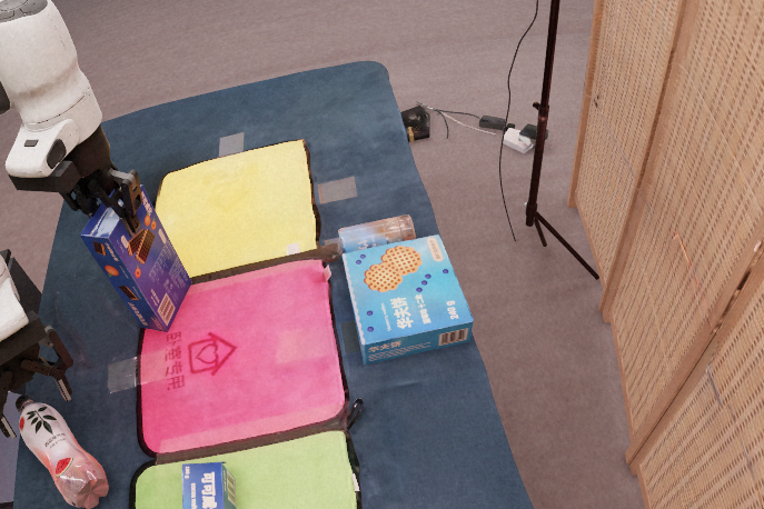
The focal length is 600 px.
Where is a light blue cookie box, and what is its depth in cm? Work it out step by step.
Pixel: (402, 321)
Endpoints: (352, 309), (460, 286)
Span in pixels = sqrt((460 - 352)^2 + (309 - 286)^2) = 110 px
Physical span: about 15.0 cm
Depth = focal length * physical span / span in pixels = 600 * 15.0 / 110 = 81.8 cm
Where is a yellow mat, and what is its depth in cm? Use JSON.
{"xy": [267, 181], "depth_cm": 103.0}
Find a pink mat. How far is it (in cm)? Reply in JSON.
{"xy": [221, 369], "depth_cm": 81.3}
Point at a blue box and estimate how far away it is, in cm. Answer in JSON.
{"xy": [159, 300], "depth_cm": 81.5}
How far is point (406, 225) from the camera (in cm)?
88.2
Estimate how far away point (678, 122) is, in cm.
107.4
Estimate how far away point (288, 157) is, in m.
1.066
